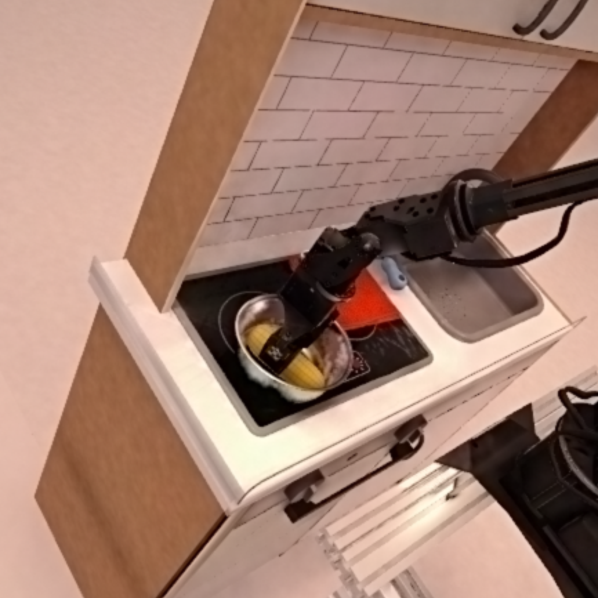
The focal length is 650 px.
Q: Report the depth value at the spot at (278, 547). Answer in a sentence.
A: The photo places the spot at (278, 547) at a depth of 38.7 inches.
Q: Distance of the spot at (568, 141) from the lens? Answer in a sentence.
A: The distance between the lens and the spot at (568, 141) is 36.0 inches.
Q: So how far away from us is the spot at (206, 269) in this picture? Answer in a sentence.
A: By my estimate, the spot at (206, 269) is 28.0 inches from the camera.
Q: Tell me the distance between the spot at (252, 548) and the spot at (206, 269). Answer in a sentence.
A: The real-world distance between the spot at (252, 548) and the spot at (206, 269) is approximately 14.8 inches.
